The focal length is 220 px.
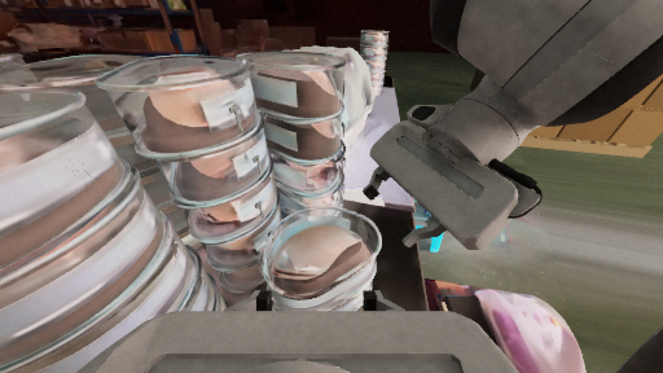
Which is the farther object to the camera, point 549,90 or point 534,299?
point 534,299

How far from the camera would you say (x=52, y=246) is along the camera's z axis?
13.0 cm

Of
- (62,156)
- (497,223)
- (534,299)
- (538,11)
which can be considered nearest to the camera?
(62,156)

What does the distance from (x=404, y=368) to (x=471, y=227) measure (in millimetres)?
158

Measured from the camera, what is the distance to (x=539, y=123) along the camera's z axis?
0.735 ft

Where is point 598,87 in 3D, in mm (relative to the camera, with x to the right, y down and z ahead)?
(185, -69, 155)

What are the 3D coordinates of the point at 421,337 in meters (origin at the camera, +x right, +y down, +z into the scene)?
(0.048, 0.081, 0.120)

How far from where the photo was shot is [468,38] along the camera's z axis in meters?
0.196

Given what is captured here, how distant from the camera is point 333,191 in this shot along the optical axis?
0.378m

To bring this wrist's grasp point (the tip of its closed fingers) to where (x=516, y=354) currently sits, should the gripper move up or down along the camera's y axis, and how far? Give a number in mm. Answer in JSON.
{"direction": "down", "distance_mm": 274}

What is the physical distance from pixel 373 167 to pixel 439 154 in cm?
40.8

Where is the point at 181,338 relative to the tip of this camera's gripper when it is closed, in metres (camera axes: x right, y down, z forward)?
(-0.067, -0.017, -0.077)

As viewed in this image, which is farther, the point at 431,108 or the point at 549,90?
the point at 431,108

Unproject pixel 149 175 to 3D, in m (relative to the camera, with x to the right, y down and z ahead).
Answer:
(-0.262, -0.016, 0.322)

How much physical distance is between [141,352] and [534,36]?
311 mm

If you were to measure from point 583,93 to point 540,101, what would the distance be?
2.6 cm

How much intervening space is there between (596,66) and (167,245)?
14.31 inches

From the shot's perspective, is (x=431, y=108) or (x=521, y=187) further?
(x=431, y=108)

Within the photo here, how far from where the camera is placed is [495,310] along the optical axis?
55.5 centimetres

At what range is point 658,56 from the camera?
138 mm

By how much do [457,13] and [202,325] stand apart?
29.5 centimetres

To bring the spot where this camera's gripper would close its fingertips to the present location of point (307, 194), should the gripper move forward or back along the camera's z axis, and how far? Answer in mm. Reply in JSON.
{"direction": "forward", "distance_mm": 172}

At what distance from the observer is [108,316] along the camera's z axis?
16.2cm

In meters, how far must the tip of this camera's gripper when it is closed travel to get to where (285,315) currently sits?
0.062

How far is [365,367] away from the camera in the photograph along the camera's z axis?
0.340ft

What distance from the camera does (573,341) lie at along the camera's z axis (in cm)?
47.7

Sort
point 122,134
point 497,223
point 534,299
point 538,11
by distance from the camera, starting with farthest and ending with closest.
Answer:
point 534,299
point 122,134
point 497,223
point 538,11
